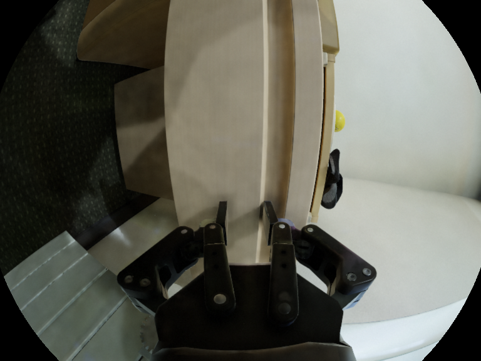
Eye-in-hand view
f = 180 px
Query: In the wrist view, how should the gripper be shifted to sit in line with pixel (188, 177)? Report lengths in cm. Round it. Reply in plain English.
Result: About 5 centimeters to the left and 3 centimeters up.
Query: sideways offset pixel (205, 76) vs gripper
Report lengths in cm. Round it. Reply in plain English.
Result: Best guess: 3 centimeters to the left.
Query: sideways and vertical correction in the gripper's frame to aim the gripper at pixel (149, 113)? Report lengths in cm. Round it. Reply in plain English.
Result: The alignment correction needed for pixel (149, 113) in the end effector's frame is 25 centimeters to the left and 11 centimeters up.
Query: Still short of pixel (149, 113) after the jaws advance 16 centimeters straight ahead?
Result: Yes
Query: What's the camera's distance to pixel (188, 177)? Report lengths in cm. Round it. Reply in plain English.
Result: That's 16 centimeters.
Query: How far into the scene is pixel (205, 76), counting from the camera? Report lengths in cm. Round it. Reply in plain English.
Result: It's about 12 centimeters away.
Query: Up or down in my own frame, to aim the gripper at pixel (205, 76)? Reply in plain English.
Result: To aim directly at pixel (205, 76), the end effector must shift, in its own frame, up.
